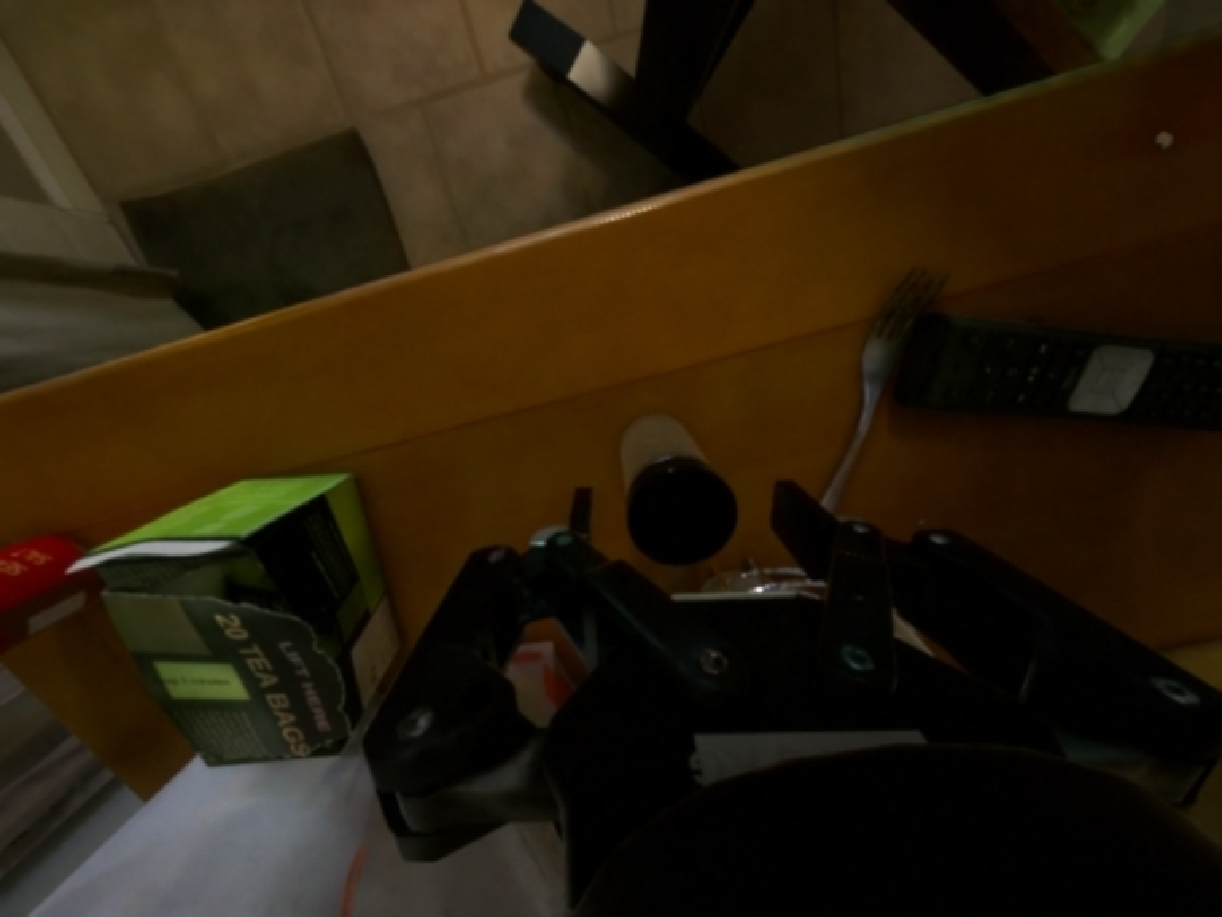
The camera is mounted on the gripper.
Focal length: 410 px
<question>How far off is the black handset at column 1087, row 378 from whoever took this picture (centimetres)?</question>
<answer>21.1 centimetres</answer>
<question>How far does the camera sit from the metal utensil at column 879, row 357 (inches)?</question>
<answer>9.1 inches</answer>
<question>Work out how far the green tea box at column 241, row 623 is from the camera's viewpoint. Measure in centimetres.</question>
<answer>17.0 centimetres</answer>
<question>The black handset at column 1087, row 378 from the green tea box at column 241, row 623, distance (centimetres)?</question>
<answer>42.0 centimetres</answer>
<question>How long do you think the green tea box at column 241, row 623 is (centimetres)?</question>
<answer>14.9 centimetres</answer>
